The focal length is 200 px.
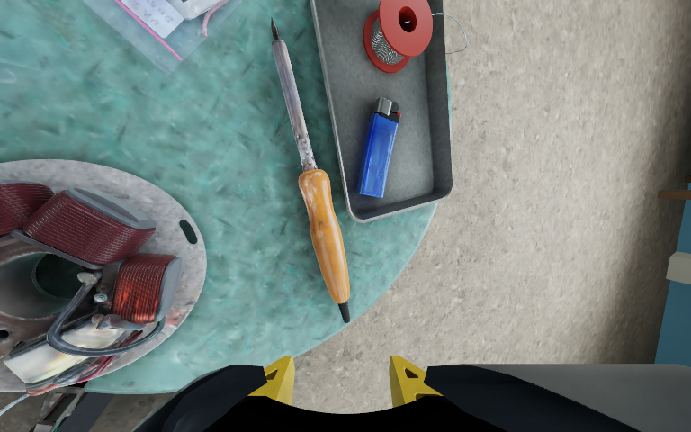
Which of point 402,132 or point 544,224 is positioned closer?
point 402,132

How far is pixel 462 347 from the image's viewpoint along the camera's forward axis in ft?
3.363

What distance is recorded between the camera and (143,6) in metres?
0.115

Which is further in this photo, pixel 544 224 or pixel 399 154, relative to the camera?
pixel 544 224

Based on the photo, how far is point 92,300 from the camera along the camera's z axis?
10.4 cm

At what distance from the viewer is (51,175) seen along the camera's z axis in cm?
11.0

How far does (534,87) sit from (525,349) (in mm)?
1471

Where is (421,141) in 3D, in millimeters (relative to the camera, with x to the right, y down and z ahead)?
(74, -72, 198)

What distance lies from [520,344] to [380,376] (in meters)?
0.985

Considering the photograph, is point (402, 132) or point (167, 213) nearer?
point (167, 213)

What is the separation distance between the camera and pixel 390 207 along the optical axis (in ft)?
0.617

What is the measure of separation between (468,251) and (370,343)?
0.592m

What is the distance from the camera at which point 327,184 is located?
15.2 centimetres

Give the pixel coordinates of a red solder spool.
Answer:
[389,53]

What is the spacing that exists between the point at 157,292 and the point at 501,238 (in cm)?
125.5

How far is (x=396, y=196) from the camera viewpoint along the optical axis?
0.197 m

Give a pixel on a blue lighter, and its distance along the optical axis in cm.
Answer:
(380, 153), 17.2 cm

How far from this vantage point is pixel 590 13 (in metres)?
0.989

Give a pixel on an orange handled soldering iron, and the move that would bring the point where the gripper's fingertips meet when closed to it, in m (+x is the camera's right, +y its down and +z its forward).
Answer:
[333,259], offset (-0.008, -0.035, 0.061)

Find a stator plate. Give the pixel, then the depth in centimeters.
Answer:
[36,220], 8.8 centimeters

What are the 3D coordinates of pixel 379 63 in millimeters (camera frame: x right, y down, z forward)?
(28, -126, 168)
